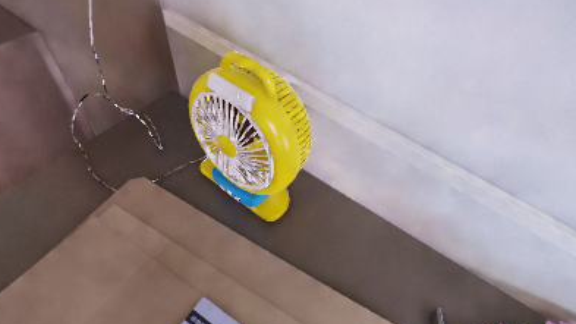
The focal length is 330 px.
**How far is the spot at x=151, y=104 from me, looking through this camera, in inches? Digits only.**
33.7

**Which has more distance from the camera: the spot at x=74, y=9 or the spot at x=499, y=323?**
spot at x=74, y=9

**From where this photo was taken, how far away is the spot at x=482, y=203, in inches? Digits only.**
19.6

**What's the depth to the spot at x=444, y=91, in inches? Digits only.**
17.9

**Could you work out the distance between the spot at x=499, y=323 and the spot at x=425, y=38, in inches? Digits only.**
18.9

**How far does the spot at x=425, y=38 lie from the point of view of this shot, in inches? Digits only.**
17.0

